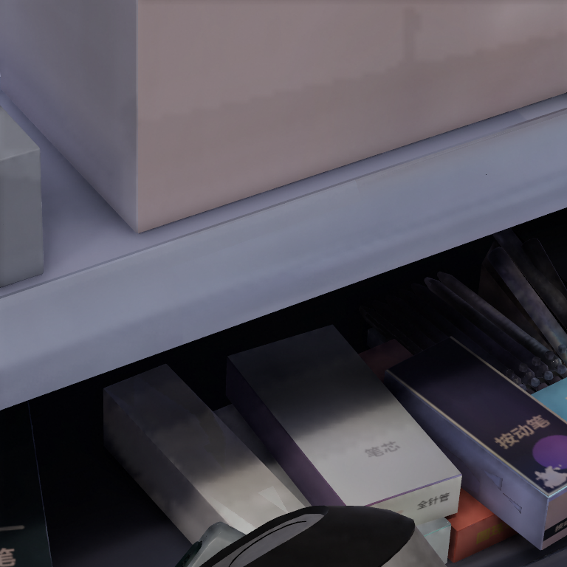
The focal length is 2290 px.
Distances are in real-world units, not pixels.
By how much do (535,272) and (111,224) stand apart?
18.43 inches

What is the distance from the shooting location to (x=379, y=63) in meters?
1.006

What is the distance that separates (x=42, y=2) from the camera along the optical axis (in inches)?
39.17

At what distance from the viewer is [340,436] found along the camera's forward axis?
1.242 meters

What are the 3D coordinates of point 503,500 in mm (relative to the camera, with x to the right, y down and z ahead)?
(119, 117, 1235)

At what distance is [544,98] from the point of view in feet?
3.539

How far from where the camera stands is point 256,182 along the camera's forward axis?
3.298 feet

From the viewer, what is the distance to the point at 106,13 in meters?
0.941

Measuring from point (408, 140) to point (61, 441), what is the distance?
366 millimetres

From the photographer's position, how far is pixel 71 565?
124.0cm

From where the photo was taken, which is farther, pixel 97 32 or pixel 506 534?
pixel 506 534

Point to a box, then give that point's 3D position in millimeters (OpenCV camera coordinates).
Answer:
(398,466), at (61, 98, 1224)

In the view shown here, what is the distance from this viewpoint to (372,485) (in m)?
1.212

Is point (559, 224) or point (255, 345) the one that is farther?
point (559, 224)

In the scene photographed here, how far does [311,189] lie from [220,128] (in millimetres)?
61

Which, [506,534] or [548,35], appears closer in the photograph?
[548,35]

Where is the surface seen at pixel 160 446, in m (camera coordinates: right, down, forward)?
(-0.067, 0.089, 1.253)

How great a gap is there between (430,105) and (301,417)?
0.270 metres
